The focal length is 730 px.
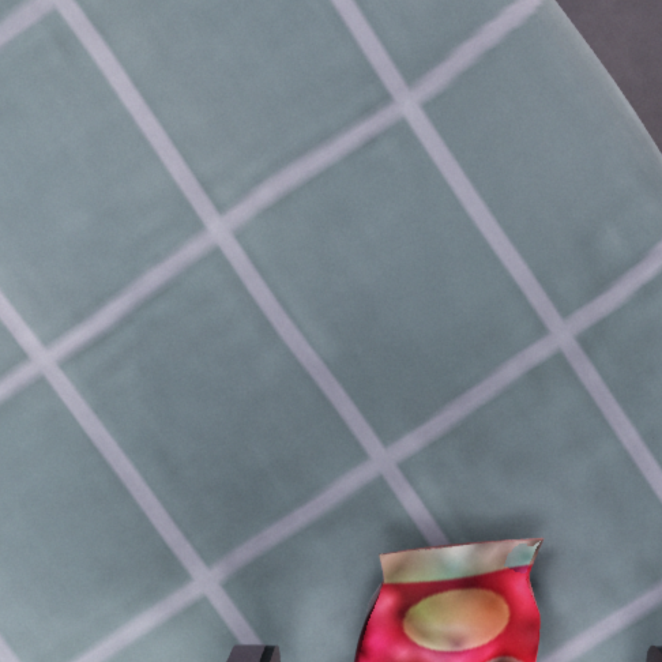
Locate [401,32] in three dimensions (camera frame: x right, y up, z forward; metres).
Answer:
(0.012, 0.050, 0.123)

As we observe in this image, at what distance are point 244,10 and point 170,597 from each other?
10.3 centimetres

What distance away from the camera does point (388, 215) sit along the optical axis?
0.125 m

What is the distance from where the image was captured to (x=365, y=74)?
124 mm

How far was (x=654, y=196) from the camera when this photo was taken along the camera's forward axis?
0.127 meters

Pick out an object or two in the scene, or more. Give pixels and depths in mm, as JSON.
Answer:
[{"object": "red candy packet", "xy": [461, 638], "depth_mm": 120}]

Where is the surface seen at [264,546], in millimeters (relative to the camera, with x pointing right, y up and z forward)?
(-11, -39, 133)

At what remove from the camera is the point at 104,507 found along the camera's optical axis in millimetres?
135

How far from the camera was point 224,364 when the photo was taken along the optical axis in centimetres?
13.0

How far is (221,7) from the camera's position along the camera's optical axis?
0.126 metres

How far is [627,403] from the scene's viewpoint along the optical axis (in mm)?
123

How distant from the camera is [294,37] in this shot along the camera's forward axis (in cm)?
12.5

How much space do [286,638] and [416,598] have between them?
0.027 metres

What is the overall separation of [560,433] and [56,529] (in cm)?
9.1

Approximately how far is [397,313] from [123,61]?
0.205ft
